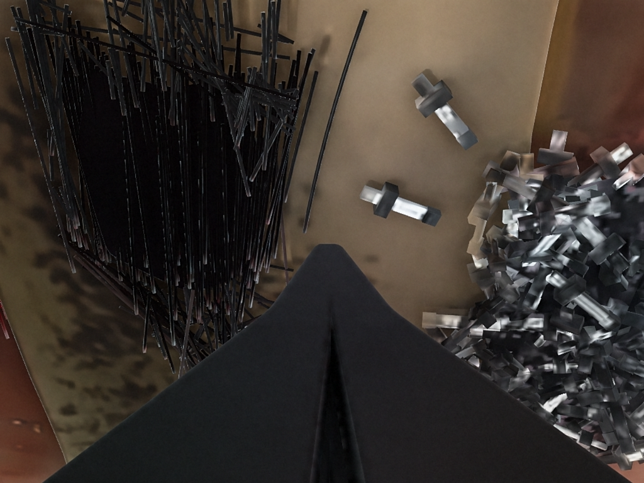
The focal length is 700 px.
camera-to-loose connector at (421, 212) distance ... 16 cm
camera-to-surface at (261, 213) distance ... 16 cm
camera-to-surface at (298, 121) distance ... 15 cm
